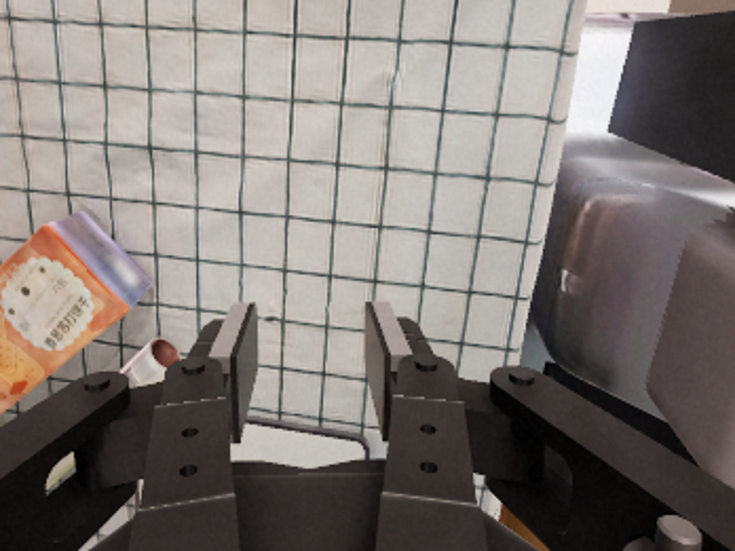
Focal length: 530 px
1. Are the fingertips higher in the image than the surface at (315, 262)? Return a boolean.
false
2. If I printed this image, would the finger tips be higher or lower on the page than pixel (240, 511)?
higher
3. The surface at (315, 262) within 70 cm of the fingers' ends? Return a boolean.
true
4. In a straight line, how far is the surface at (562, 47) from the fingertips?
12 in
